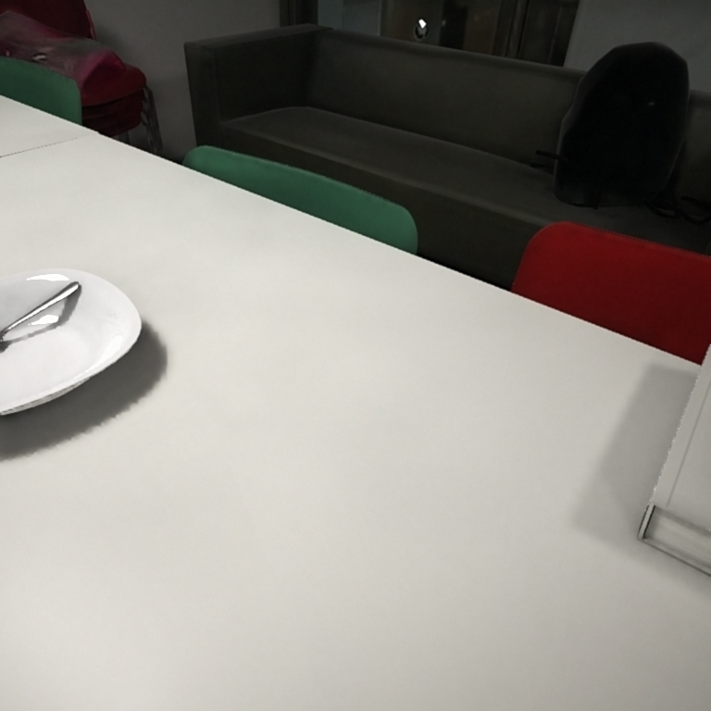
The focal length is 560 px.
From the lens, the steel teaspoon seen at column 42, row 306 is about 56.2 centimeters away.
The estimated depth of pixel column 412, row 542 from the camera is 39.8 centimeters.
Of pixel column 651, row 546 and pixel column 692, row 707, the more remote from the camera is pixel column 651, row 546.
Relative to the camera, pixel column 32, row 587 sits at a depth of 36.1 centimeters.
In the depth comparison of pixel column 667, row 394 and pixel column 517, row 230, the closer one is pixel column 667, row 394.
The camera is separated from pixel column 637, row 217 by 168.8 centimeters.
